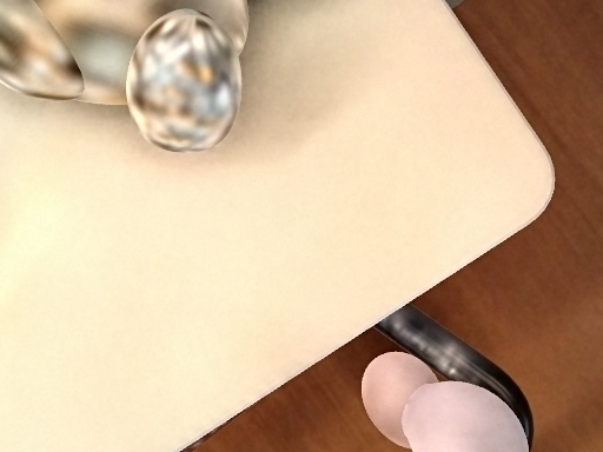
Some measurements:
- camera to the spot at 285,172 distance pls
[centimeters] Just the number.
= 17.7
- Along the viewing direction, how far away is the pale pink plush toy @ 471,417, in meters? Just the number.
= 0.132
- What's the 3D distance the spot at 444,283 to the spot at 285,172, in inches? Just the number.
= 4.3
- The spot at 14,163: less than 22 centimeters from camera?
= Yes.
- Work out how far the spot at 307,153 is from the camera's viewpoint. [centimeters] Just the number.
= 17.6
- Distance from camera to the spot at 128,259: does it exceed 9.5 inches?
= No.
